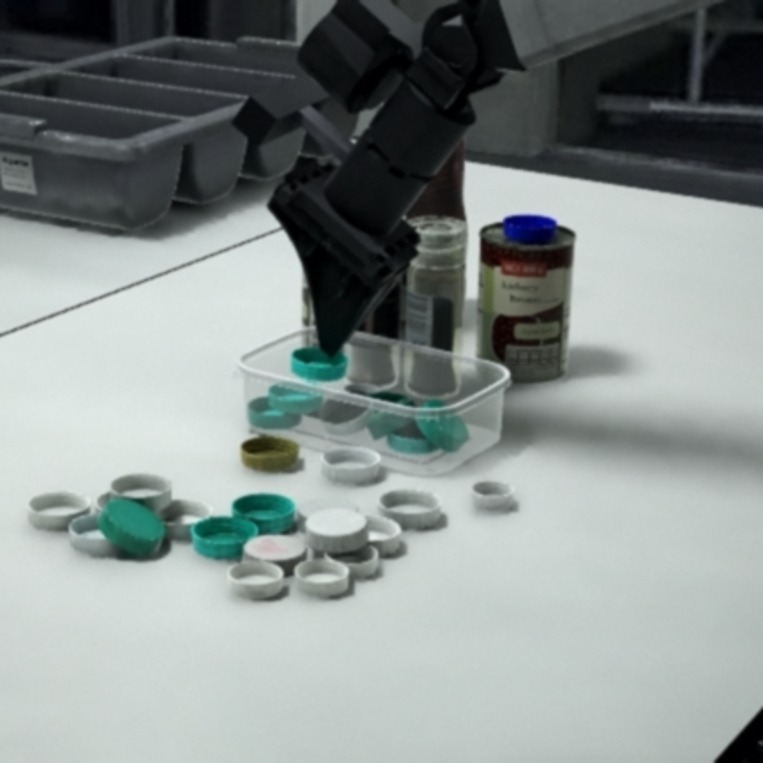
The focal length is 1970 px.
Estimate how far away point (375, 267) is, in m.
1.338
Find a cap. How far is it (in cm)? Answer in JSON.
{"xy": [156, 497], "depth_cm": 124.2}
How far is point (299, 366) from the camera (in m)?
1.386
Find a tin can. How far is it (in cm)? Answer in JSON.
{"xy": [534, 354], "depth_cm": 151.8}
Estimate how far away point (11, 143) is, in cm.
189.5
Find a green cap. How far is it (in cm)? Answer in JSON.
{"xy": [332, 371], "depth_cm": 138.3}
